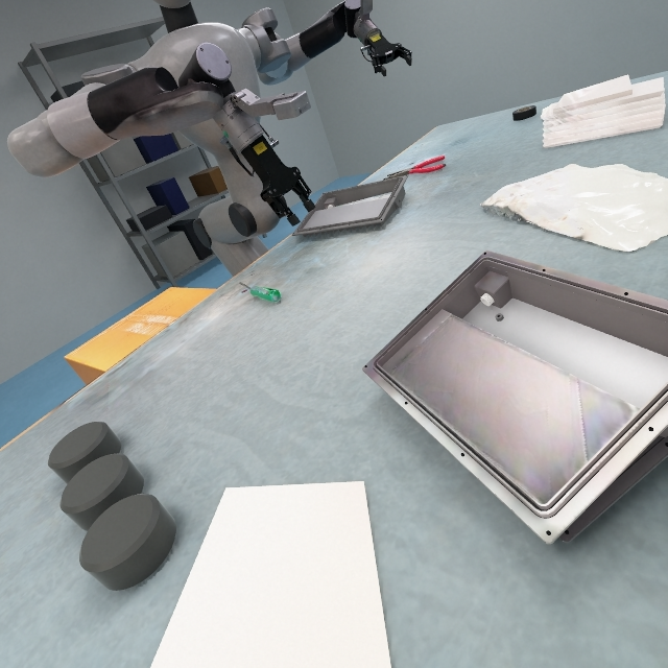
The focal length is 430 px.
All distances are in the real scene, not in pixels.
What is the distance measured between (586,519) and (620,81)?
3.300 ft

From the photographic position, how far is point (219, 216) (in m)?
1.369

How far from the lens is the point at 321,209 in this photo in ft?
3.256

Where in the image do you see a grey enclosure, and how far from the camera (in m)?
(558,399), 0.282 m

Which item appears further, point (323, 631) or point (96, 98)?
point (96, 98)

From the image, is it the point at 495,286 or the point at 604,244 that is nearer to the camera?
the point at 495,286

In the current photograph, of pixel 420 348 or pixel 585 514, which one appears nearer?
pixel 585 514

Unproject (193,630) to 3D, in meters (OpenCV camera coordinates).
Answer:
(-0.094, 0.199, 0.286)

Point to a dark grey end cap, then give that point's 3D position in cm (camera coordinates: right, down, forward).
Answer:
(130, 544), at (-15.4, 16.0, 32.4)

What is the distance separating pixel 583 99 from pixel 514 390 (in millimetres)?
847

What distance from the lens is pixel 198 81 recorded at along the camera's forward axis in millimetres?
661

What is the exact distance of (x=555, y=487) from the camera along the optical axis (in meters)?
0.248

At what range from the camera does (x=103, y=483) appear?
1.297 ft

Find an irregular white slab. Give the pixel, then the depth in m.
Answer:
(582, 209), 0.563 m

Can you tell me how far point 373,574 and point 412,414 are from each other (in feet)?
0.384

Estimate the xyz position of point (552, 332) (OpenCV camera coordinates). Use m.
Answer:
(0.181, -0.001, 0.352)

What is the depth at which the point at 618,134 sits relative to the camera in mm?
814

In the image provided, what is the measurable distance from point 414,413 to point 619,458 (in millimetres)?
139

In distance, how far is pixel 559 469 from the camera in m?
0.253

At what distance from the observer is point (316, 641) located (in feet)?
0.839
